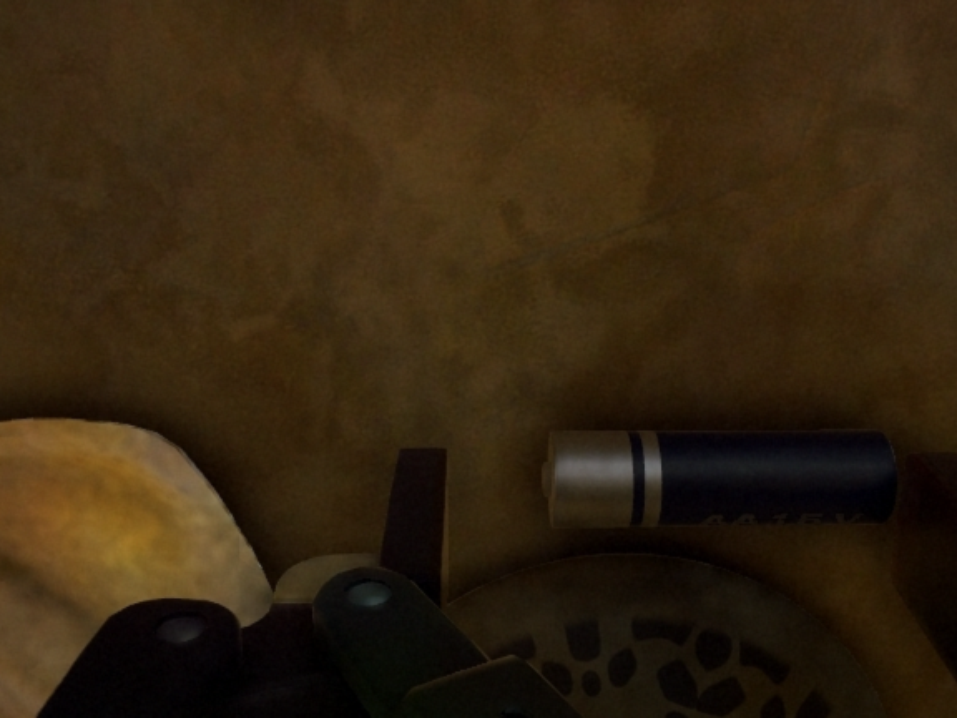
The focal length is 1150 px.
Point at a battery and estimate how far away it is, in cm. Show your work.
Position in the image: (582, 492)
Edges: (542, 479), (897, 477)
Size in the image = sqrt((897 - 542)**2 + (479 - 477)**2) = 355 px
True size ~ 5.1 cm
Distance = focal length * true size / size in the image = 1150 * 5.1 / 355 = 16.5 cm
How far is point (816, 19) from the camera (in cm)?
15.8
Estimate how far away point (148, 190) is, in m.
0.163
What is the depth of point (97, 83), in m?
0.158
